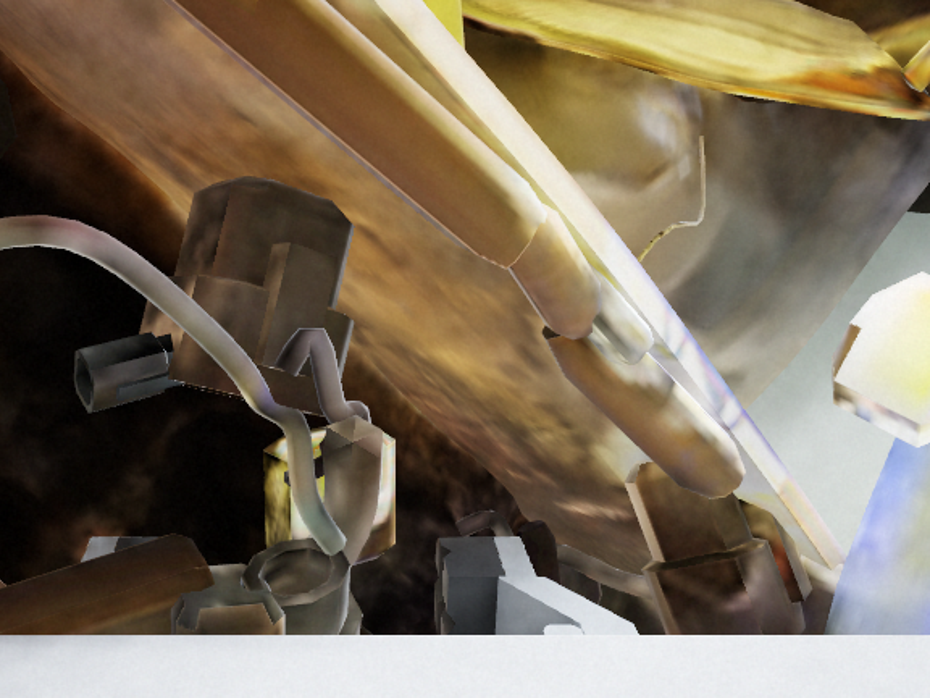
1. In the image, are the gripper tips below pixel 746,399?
yes
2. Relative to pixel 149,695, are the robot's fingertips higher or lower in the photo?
higher
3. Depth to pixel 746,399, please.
36 cm
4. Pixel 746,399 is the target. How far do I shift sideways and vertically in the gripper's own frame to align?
right 14 cm, then down 2 cm
